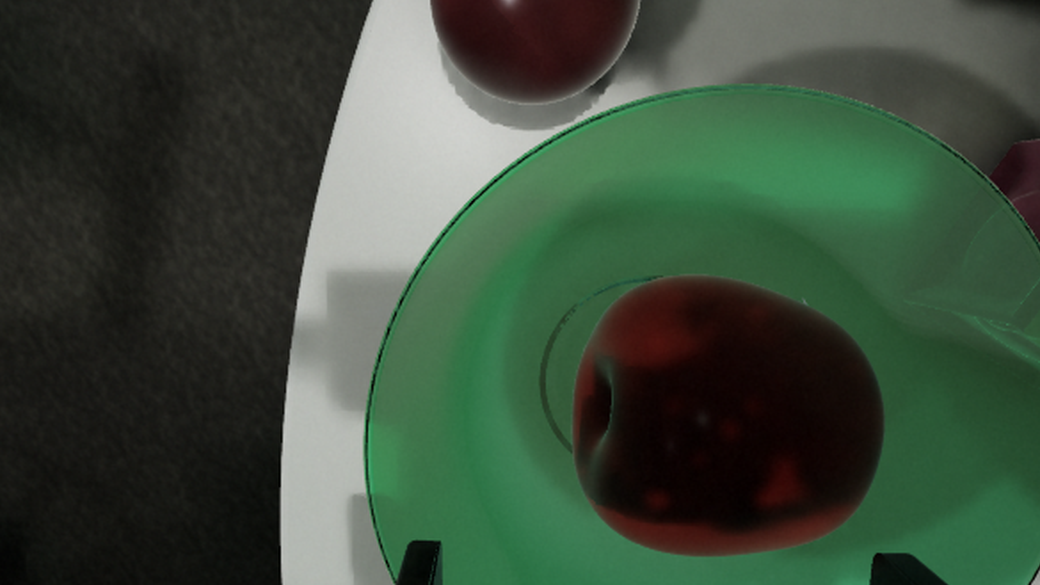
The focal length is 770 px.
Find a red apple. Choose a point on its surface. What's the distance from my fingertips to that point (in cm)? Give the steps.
Where the fingertips would meet: at (640, 562), depth ~ 16.8 cm
Red apple: at (749, 384), depth ~ 17.1 cm
Ahead = object depth - fingertip depth = 17.1 - 16.8 = 0.3 cm
Right of the fingertips ~ 2.5 cm
Down from the fingertips ~ -3.9 cm
Straight-line distance = sqrt(ahead**2 + right**2 + down**2) = sqrt(0.3**2 + 2.5**2 + (-3.9)**2) = 4.6 cm
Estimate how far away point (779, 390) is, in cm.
17.2
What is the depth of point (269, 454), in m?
1.04
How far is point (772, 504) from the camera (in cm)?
17.7
